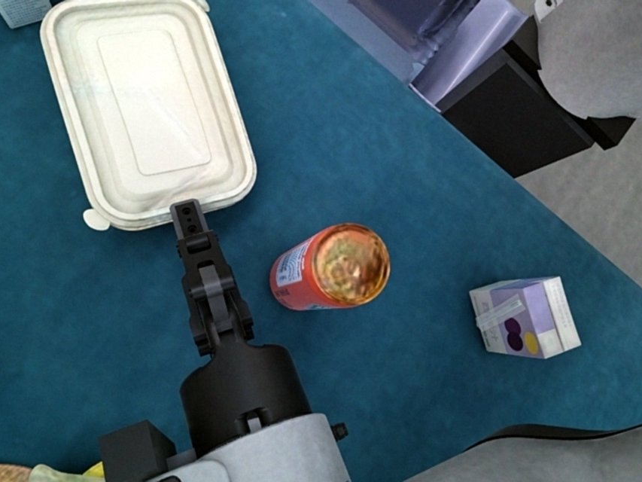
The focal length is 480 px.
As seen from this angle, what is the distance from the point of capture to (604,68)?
493mm

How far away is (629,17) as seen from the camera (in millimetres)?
450

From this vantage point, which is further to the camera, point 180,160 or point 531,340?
point 531,340

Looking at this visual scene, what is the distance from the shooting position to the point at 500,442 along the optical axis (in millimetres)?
246

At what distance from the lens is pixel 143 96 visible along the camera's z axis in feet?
1.224

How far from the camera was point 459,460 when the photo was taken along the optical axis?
233mm

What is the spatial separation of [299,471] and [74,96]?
307 mm

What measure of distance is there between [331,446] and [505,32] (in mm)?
959

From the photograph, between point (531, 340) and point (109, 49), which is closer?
point (109, 49)

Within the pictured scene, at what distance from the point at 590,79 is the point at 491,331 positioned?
283mm

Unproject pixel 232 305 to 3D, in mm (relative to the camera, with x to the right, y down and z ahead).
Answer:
(-55, 40, 298)

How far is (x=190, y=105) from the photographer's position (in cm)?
38.5

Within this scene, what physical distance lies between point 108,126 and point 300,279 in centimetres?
18.7

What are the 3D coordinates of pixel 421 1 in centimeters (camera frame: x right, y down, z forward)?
(12.9, -30.8, 62.4)

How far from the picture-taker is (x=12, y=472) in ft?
1.237

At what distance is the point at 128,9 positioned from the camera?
15.22 inches

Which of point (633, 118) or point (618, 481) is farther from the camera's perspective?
point (633, 118)

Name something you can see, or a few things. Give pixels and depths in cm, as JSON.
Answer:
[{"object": "red drink can", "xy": [313, 273], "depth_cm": 31.1}, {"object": "purple carton", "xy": [532, 315], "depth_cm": 41.8}]
